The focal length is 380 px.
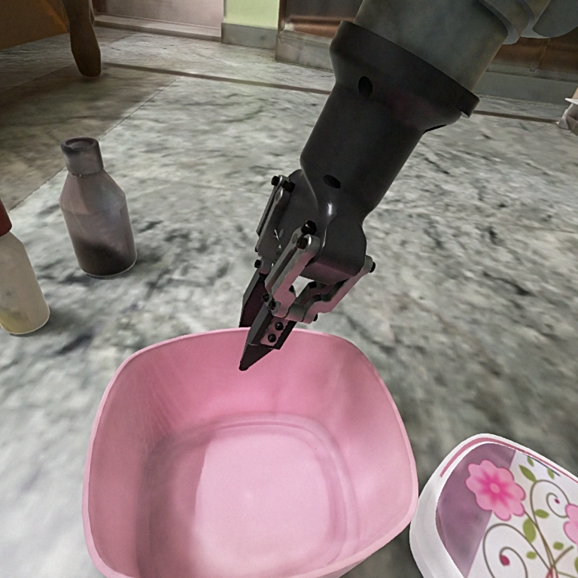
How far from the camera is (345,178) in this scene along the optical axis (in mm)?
180

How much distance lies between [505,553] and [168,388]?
246 millimetres

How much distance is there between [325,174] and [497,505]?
0.255 m

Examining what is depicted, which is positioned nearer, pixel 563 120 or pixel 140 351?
pixel 140 351

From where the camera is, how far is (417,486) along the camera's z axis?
19.6 centimetres

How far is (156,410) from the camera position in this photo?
278mm

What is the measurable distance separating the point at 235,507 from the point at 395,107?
0.872 ft

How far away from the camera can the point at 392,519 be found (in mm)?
207

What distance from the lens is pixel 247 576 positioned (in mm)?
240

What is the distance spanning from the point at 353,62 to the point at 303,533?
0.279 meters

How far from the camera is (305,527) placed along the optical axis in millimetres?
263

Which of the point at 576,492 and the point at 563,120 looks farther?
the point at 563,120

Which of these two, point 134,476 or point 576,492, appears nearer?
point 134,476

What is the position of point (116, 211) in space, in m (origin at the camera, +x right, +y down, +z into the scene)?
(-0.182, -0.081, 0.405)

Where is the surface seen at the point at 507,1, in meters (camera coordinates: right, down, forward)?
(0.078, -0.103, 0.137)

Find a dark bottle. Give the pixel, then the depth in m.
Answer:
[108, 229], 0.407 m

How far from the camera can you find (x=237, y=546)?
0.251 meters

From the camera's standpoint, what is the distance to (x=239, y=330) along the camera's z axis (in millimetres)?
266
